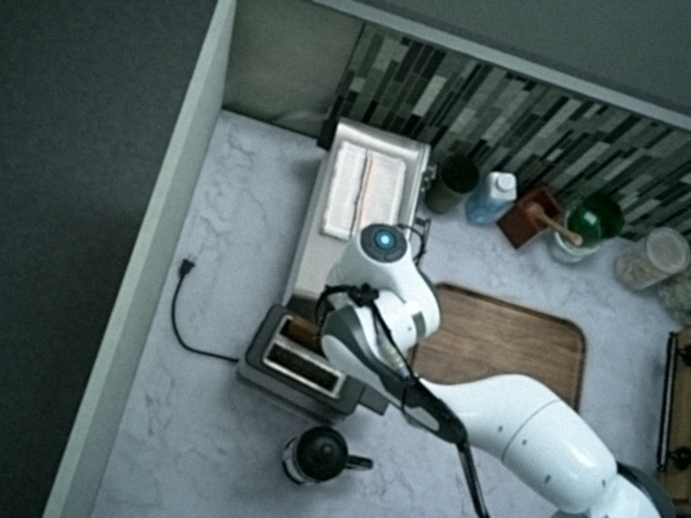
Prompt: Of the brown wooden holder at (513, 227) and point (91, 44), which sits deeper in the scene?
A. the brown wooden holder at (513, 227) B. point (91, 44)
Response: B.

Prompt: Let me know the depth of the green cup at (596, 224).
A. 8.9 feet B. 3.9 feet C. 13.3 feet D. 5.9 feet
Response: D.

Prompt: The blue bottle at (477, 205) is how far from the camera?
A. 2.7 feet B. 5.8 feet
Response: B.

Prompt: Looking at this photo, what's the depth of point (578, 32)?
A. 4.8 feet B. 9.7 feet
Response: B.

Prompt: Estimate the camera's range to the dark cylindrical container at (438, 200).
A. 5.8 feet B. 11.1 feet
Response: A.

